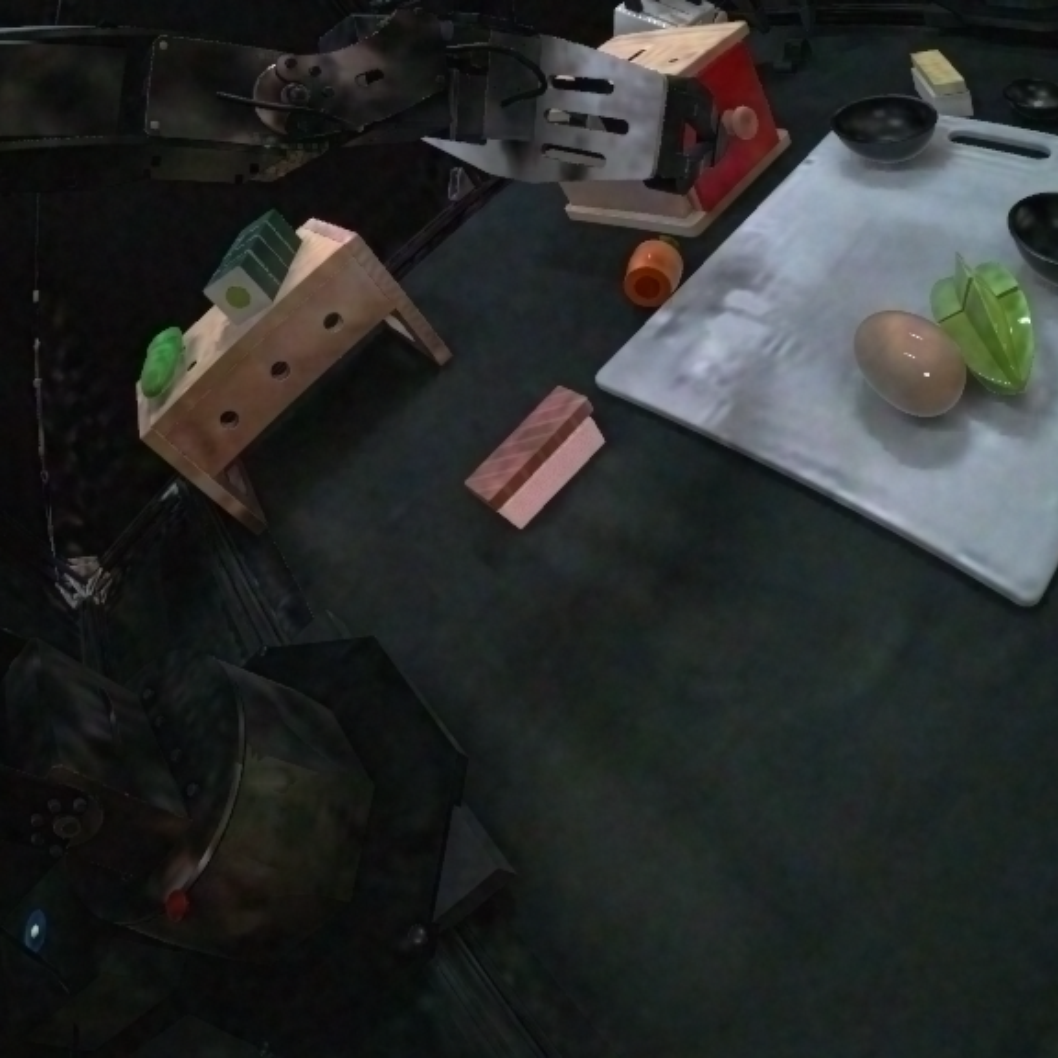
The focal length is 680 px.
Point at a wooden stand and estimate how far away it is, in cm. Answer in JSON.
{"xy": [180, 412], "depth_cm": 43.9}
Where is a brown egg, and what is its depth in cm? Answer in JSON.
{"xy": [902, 370], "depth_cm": 23.0}
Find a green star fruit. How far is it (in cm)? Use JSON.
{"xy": [1000, 355], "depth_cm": 20.9}
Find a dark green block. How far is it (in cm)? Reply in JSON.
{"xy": [234, 292], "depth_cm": 42.6}
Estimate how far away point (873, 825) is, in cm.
18.6
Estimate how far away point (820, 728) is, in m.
0.218
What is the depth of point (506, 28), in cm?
21.0
